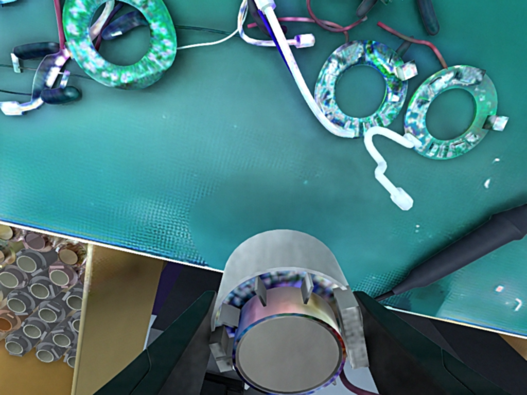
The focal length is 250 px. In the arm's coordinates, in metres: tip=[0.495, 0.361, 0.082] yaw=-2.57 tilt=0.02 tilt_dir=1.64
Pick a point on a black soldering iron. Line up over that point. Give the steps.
Black soldering iron: pixel (494, 231)
Spot straight below the gripper: (273, 217)
Error right in the picture ~ 0.154 m
Error up in the picture ~ -0.003 m
Picture right, in the arm's axes = (cos(yaw), sin(yaw)) = (cos(-2.57), sin(-2.57)) = (-0.841, -0.541)
Picture up, in the arm's axes = (-sin(yaw), cos(yaw)) = (0.541, -0.841)
Move = error right * picture right + error up * picture up = 0.154 * (-0.841, -0.541) + (-0.003) * (0.541, -0.841) = (-0.131, -0.081) m
Goal = tip + move = (0.495, 0.361) + (-0.131, -0.081) = (0.364, 0.280) m
Distance to move = sqrt((-0.131)**2 + (-0.081)**2) = 0.154 m
Lined up before moving (within 0.02 m)? 0.154 >= 0.02, so no
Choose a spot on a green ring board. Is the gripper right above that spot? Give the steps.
Green ring board: pixel (456, 75)
Spot straight below the gripper: (273, 217)
Error right in the picture ~ 0.111 m
Error up in the picture ~ 0.097 m
Picture right, in the arm's axes = (cos(yaw), sin(yaw)) = (cos(-2.57), sin(-2.57)) = (-0.841, -0.541)
Picture up, in the arm's axes = (-sin(yaw), cos(yaw)) = (0.541, -0.841)
Move = error right * picture right + error up * picture up = 0.111 * (-0.841, -0.541) + 0.097 * (0.541, -0.841) = (-0.041, -0.142) m
Goal = tip + move = (0.495, 0.361) + (-0.041, -0.142) = (0.454, 0.219) m
Distance to move = sqrt((-0.041)**2 + (-0.142)**2) = 0.148 m
Lined up (within 0.02 m)? 0.148 >= 0.02, so no
